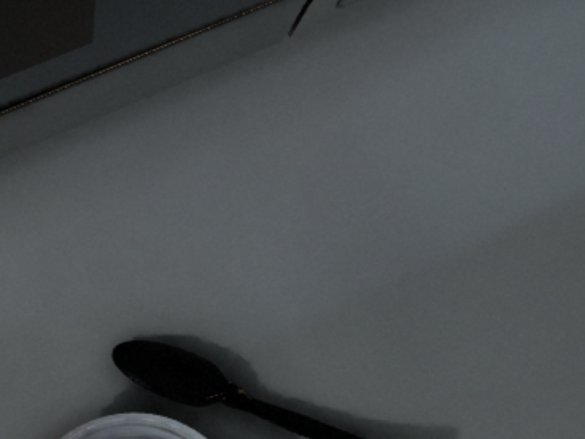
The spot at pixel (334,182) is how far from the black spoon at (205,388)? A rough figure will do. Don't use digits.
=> eleven centimetres
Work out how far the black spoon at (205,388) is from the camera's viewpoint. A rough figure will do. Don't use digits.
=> forty-five centimetres
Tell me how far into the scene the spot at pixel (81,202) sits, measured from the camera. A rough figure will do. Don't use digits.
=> forty-six centimetres
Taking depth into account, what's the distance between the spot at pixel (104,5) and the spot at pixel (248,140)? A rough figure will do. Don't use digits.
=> sixteen centimetres
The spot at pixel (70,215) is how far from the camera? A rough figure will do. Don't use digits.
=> forty-six centimetres
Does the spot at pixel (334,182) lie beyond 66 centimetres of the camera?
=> no
